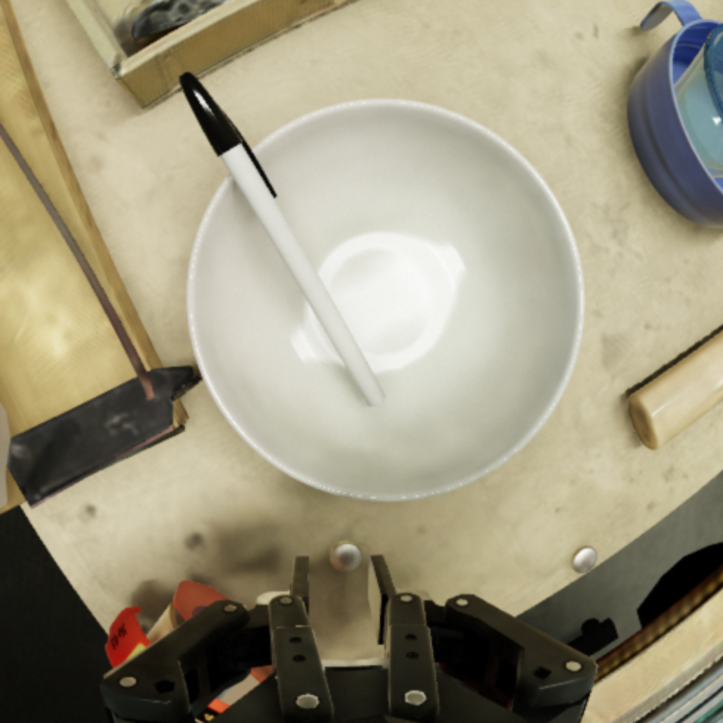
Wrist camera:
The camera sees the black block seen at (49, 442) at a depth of 192mm.
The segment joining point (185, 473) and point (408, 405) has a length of 105mm.
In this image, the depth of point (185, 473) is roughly 222mm.
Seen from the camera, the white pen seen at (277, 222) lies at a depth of 170mm.
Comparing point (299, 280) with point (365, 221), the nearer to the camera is point (299, 280).
